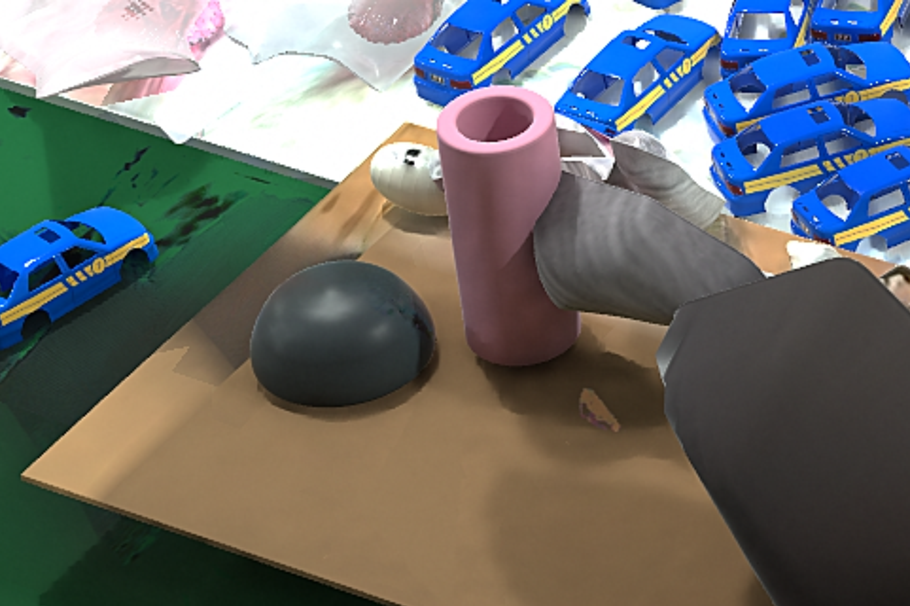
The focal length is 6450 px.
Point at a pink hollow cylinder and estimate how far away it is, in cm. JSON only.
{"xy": [487, 218], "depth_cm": 361.3}
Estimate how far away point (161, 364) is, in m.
3.723
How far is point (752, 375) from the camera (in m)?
3.431
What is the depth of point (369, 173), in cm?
384.5
